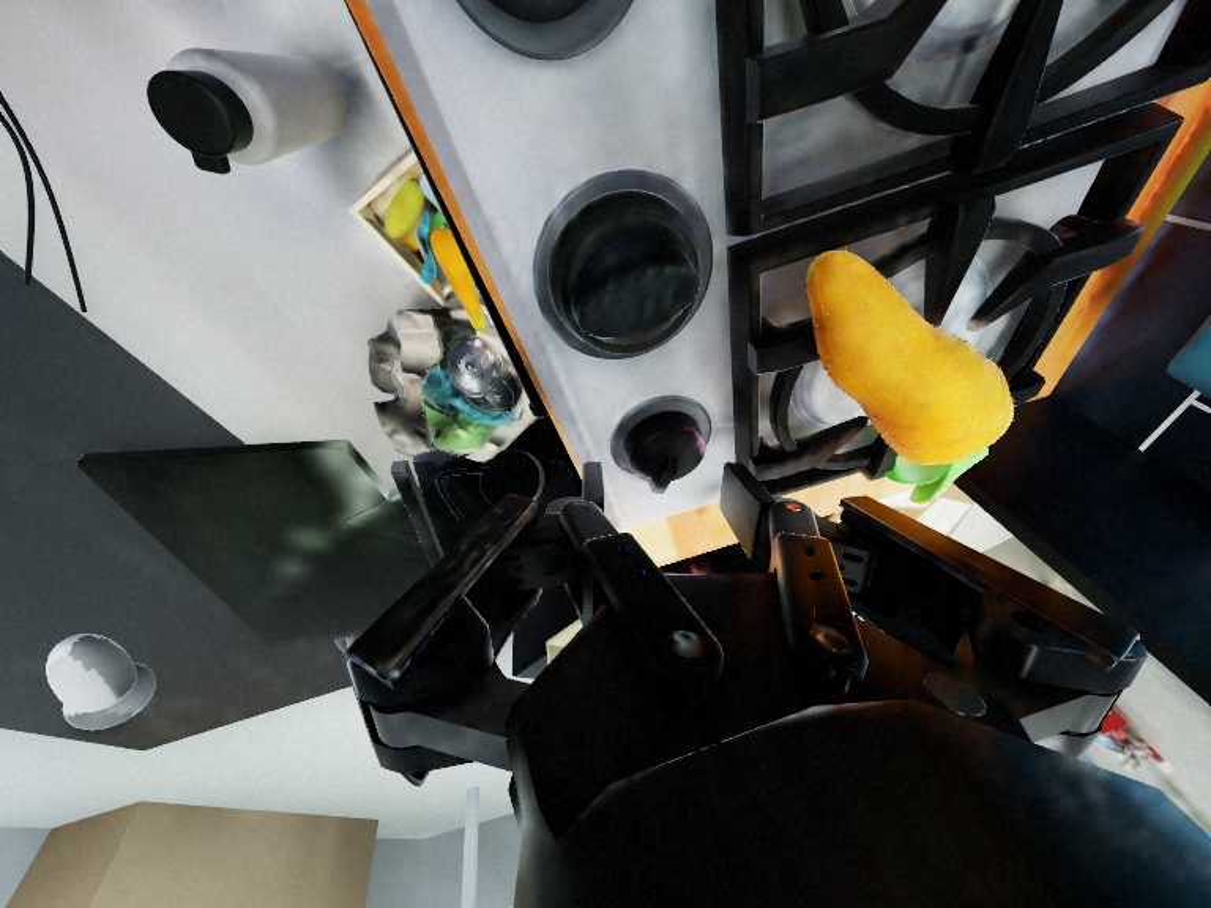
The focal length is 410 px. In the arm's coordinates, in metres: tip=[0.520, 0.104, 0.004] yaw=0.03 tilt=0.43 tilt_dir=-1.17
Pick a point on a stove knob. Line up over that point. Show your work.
Stove knob: pixel (680, 437)
Spot straight below the gripper: (652, 459)
Error right in the image ≈ 0.011 m
Error up in the image ≈ 0.012 m
Image right, in the arm's axes = (cos(yaw), sin(yaw)) = (cos(0.03), sin(0.03)) = (1.000, 0.030)
Image up, in the arm's axes = (-sin(yaw), cos(yaw)) = (-0.030, 1.000)
Move = error right * image right + error up * image up = 0.011 * (1.000, 0.030) + 0.012 * (-0.030, 1.000) = (0.011, 0.012) m
New position = tip + move = (0.520, 0.104) + (0.011, 0.012) = (0.531, 0.116) m
Distance to move = sqrt(0.011^2 + 0.012^2) = 0.016 m
Lined up before moving (within 0.02 m)? 0.016 < 0.02, so yes
